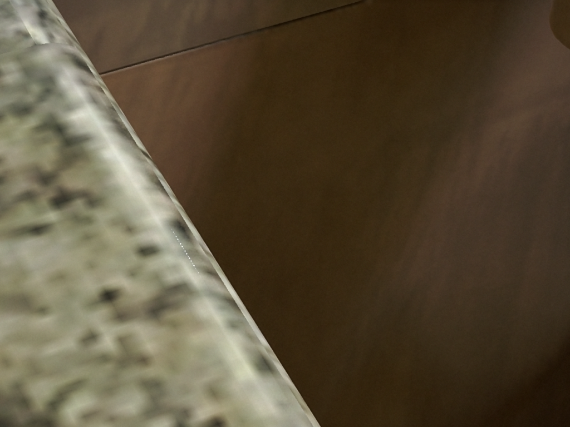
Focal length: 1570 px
Who's farther from the camera here, the point at 6,167 or the point at 196,112?
Between the point at 6,167 and the point at 196,112, the one lying at greater depth is the point at 196,112.
How far away does the point at 170,331 sit from the point where this was shot?
The point at 170,331 is at a depth of 15.1 in.
Which one is closer up, the point at 511,77 or the point at 409,352?
Comparing the point at 511,77 and the point at 409,352, the smaller distance from the camera belongs to the point at 511,77.
